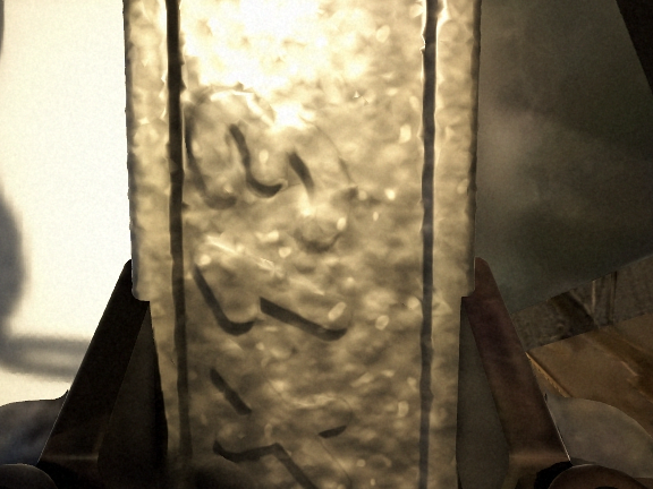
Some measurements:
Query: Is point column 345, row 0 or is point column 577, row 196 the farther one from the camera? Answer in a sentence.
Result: Point column 577, row 196 lies farther out.
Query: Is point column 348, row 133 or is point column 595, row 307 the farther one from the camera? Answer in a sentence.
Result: Point column 595, row 307 lies farther out.
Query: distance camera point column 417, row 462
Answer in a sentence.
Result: The camera is 0.083 meters from point column 417, row 462.
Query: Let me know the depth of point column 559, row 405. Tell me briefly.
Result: About 0.067 meters.
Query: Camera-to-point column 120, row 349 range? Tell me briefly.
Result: Somewhere near 0.070 meters.
